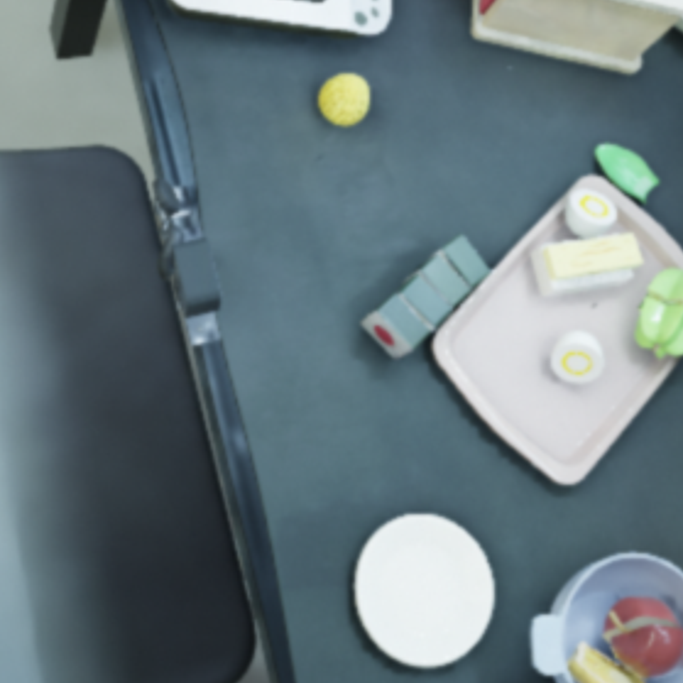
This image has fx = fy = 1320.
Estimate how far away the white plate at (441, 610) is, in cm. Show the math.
Real size ≈ 9.9 cm
Opposite edges: (424, 514), (424, 667)
Apparent size = 667 - 514 = 153 px
Depth = focal length · real size / apparent size = 1320 · 9.9 / 153 = 85.4 cm
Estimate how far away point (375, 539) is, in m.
0.90
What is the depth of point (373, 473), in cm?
92.9
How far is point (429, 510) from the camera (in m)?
0.93
